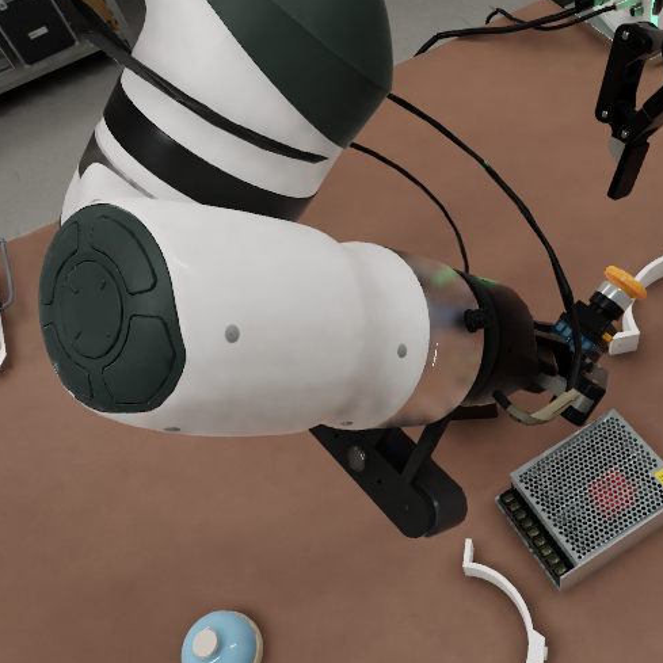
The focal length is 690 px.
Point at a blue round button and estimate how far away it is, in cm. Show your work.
Position in the image: (208, 644)
Edges: (182, 653), (263, 653)
Size in the image = 263 − 182 = 81 px
Real size ≈ 6.4 cm
Depth = focal length × real size / size in the image = 690 × 6.4 / 81 = 54.5 cm
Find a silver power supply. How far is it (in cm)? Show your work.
Position in the image: (598, 498)
Edges: (523, 541), (656, 453)
Size in the image = √((656 − 523)² + (541 − 453)²) = 159 px
Real size ≈ 13.0 cm
Depth = focal length × real size / size in the image = 690 × 13.0 / 159 = 56.4 cm
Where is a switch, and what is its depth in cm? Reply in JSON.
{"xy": [598, 330], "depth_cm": 48.8}
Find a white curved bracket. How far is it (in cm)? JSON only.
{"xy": [533, 655], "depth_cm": 51.0}
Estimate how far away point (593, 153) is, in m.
0.83
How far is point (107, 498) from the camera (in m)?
0.69
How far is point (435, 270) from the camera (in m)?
0.33
